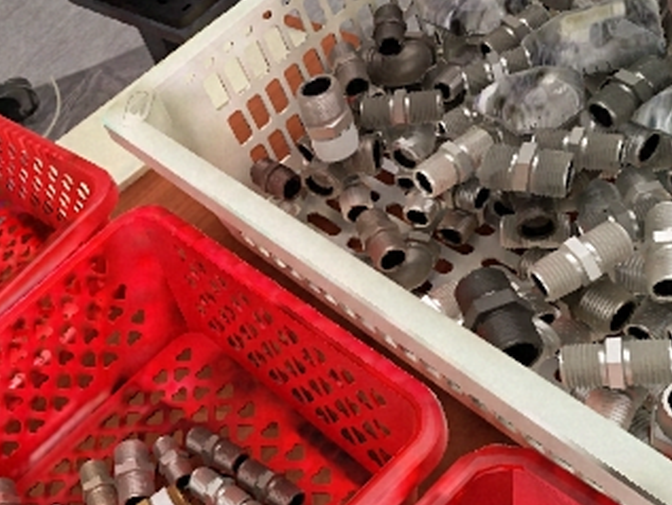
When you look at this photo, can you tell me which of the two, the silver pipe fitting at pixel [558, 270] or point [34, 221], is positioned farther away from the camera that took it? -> Point [34, 221].
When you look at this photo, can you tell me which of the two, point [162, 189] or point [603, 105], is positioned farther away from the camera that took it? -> Point [162, 189].
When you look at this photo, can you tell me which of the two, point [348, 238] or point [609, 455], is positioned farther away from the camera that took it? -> Point [348, 238].
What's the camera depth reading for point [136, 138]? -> Roughly 47.7cm.
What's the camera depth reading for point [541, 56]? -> Roughly 51.1cm.
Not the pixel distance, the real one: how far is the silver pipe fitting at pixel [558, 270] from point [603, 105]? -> Roughly 10.9cm.
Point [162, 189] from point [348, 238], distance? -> Roughly 17.4cm.
